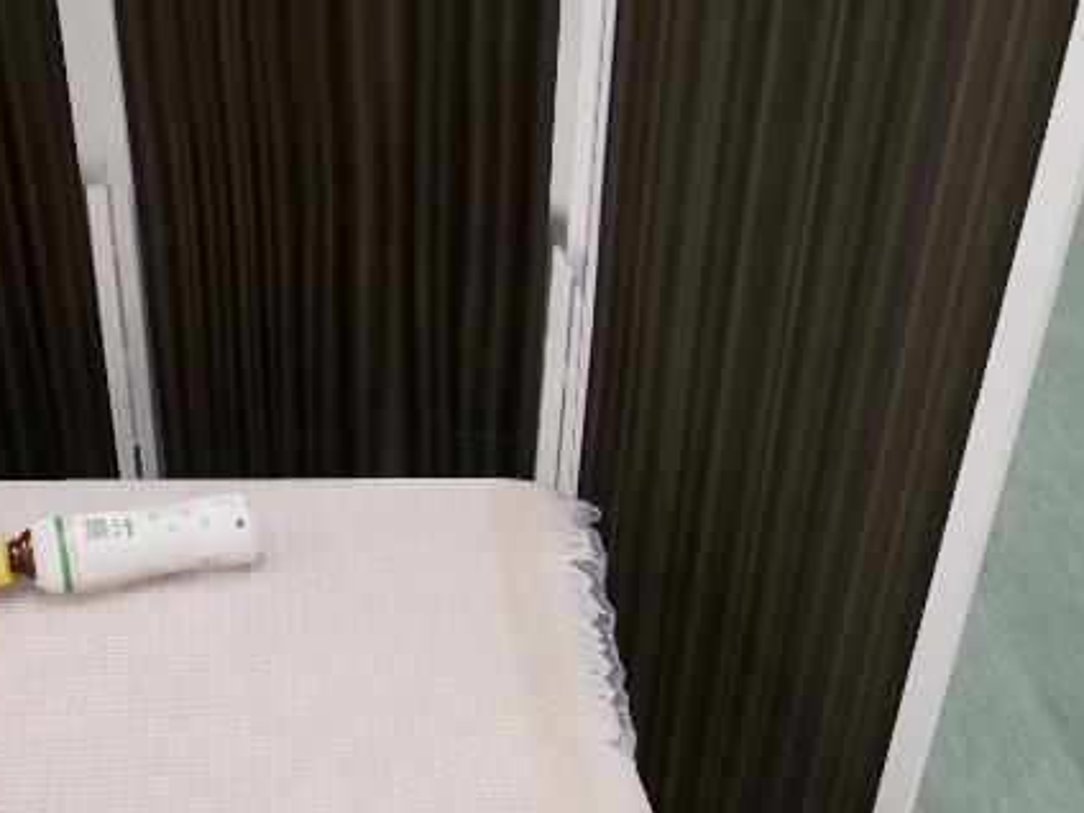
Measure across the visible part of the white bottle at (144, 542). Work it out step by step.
Physical size ≈ 20.1 cm
Edges: (10, 561), (257, 528)
Size in the image = √((257 − 10)² + (561 − 528)²) = 249 px
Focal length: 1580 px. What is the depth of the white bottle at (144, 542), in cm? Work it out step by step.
Distance = focal length × physical size / size in the image = 1580 × 20.1 / 249 = 127.5 cm
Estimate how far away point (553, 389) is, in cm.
164.8
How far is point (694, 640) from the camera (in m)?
1.673
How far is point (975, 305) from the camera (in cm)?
126.0
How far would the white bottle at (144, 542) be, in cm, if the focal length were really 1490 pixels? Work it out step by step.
Distance = focal length × physical size / size in the image = 1490 × 20.1 / 249 = 120.3 cm
